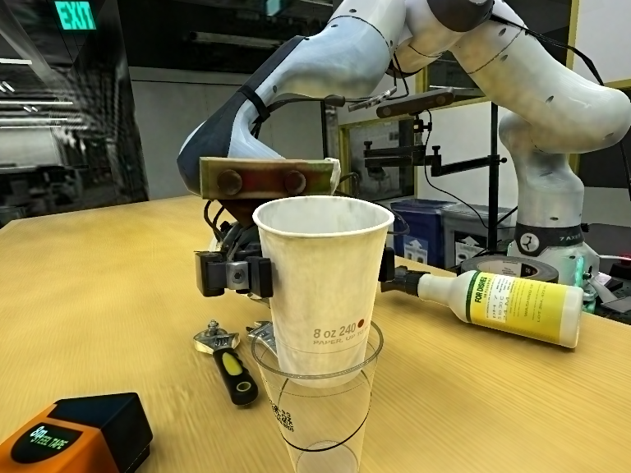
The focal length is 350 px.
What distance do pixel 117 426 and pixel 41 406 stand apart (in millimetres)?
170

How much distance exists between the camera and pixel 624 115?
0.56 m

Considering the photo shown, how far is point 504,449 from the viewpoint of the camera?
277 mm

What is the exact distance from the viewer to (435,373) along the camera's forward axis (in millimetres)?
375

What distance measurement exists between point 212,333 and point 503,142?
2.337ft

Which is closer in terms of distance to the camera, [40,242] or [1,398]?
[1,398]

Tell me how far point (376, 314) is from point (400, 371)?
5.47 inches

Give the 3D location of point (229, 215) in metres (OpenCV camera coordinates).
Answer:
(-0.356, -0.087, 1.473)

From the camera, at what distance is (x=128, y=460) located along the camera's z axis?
26.9 centimetres

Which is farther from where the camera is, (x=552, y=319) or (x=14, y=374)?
(x=14, y=374)

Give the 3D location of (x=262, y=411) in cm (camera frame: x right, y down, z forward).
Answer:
(-5.0, 16.5, 33.4)

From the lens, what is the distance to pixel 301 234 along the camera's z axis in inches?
6.88

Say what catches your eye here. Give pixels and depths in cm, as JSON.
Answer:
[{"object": "light grey equipment", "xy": [610, 299], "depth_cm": 64.2}, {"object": "spray bottle", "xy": [479, 293], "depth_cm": 43.6}, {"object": "black handled wrench", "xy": [227, 365], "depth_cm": 37.8}]

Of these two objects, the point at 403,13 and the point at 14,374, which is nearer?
the point at 14,374

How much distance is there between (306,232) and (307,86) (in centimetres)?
30.9

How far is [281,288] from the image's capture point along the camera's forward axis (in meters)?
0.20

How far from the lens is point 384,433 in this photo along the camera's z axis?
300 mm

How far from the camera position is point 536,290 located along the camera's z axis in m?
0.41
